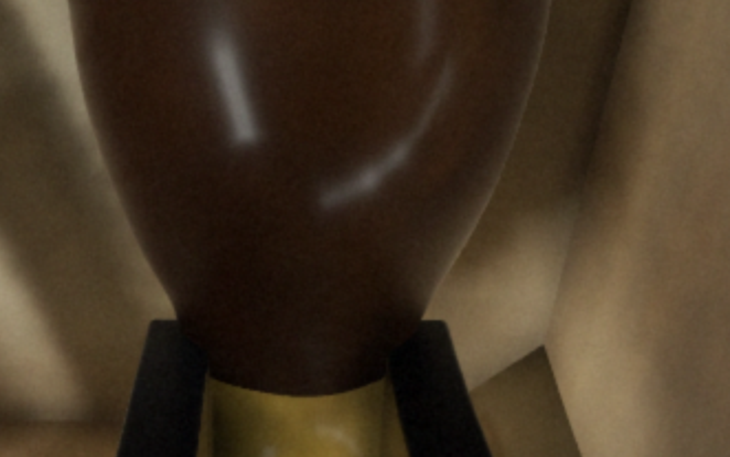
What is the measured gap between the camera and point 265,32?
0.081 m

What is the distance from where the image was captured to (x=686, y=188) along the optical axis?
11.2 cm

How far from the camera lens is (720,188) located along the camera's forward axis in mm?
105

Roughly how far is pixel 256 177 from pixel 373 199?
0.033 ft

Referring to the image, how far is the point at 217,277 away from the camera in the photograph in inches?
3.81

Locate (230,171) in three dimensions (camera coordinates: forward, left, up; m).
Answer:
(0.086, 0.011, 0.005)

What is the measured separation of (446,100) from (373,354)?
1.22 inches

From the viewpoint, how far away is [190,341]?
0.109 metres

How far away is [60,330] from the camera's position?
0.149 meters

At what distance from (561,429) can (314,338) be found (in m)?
0.057

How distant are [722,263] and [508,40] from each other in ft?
0.105

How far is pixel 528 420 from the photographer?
0.151m

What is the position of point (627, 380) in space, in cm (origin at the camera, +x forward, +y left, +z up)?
(12.7, -3.0, -1.8)

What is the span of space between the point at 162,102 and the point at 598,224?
7.0 centimetres

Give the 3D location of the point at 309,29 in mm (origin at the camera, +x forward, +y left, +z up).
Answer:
(81, 4, 15)

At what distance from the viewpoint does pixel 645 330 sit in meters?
0.122

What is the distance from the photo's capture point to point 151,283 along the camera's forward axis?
0.146 meters
